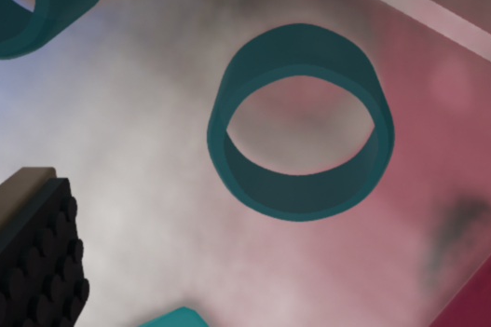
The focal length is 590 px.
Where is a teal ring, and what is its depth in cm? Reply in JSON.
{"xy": [254, 187], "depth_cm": 12.6}
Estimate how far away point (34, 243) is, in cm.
6.4
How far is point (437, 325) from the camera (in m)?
0.14
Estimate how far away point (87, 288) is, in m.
0.08
